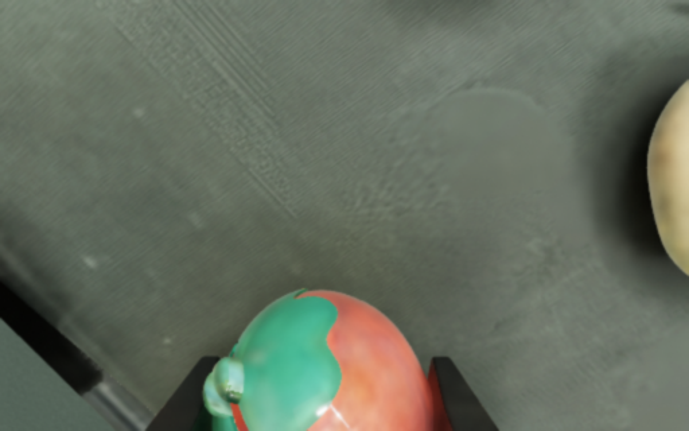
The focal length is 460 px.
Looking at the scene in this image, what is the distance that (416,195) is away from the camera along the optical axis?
0.456 ft

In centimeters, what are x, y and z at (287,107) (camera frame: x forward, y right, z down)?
(13.4, -1.7, -3.1)

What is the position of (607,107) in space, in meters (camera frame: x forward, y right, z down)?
(0.127, 0.072, -0.030)

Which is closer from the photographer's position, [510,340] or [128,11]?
[128,11]

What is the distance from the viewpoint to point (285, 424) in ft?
0.27

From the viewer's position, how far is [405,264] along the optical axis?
14.6 centimetres

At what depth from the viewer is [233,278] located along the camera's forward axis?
0.502 feet

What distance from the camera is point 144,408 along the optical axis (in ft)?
0.57

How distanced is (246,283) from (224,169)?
39 millimetres

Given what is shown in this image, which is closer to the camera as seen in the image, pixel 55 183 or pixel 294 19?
pixel 294 19

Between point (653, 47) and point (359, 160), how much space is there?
0.08 meters

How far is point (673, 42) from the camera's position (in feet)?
0.40

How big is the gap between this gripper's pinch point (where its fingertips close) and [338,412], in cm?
3.0

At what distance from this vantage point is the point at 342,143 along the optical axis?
0.14m

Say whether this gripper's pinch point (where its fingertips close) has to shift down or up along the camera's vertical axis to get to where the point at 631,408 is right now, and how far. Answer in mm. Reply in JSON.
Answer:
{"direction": "down", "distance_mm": 28}

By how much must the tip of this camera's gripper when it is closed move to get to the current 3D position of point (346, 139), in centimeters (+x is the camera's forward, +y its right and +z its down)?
(2.4, 0.6, -5.9)

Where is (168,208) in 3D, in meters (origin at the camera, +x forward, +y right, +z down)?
(0.147, -0.056, -0.002)

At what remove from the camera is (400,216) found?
0.14 metres

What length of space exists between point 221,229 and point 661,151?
0.399 feet

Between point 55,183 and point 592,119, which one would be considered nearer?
point 592,119

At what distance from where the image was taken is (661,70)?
0.12 metres

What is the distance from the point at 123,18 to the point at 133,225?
62 millimetres

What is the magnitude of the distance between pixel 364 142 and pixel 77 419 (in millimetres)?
516

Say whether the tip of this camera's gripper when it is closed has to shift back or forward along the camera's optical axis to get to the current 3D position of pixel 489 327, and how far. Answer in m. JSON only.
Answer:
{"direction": "forward", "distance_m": 0.039}

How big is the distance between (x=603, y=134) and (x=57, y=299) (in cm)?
18.3
